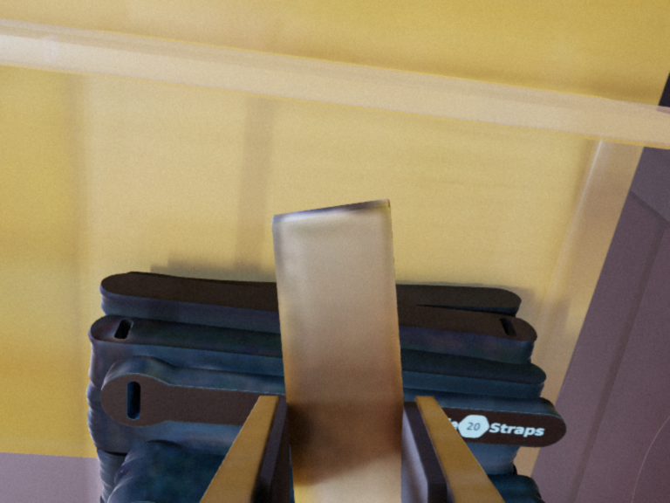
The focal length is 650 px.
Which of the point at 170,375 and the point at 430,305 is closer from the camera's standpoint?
the point at 170,375

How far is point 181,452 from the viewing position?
0.969 ft

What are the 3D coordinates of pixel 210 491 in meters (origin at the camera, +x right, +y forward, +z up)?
(-0.019, 0.099, -0.036)

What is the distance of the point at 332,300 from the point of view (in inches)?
5.06

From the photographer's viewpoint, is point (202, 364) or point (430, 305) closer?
point (202, 364)

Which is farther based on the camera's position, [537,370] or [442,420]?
[537,370]

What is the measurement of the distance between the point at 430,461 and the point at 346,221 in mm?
45

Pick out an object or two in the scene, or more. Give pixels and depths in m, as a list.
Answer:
- flat rectangular block (353, 244): 0.123 m

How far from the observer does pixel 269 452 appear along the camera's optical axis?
11.3cm

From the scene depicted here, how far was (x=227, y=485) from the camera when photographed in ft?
0.331

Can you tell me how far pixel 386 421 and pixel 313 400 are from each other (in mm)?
17

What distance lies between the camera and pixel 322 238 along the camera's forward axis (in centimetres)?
12.3

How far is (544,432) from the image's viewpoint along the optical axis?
290mm

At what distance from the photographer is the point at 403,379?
0.940 feet

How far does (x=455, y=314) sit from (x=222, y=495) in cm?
22.5

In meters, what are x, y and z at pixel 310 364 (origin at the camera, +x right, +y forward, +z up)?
(-0.005, 0.135, -0.023)

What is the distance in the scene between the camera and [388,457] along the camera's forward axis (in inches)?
5.75

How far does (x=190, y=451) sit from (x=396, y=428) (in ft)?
0.604
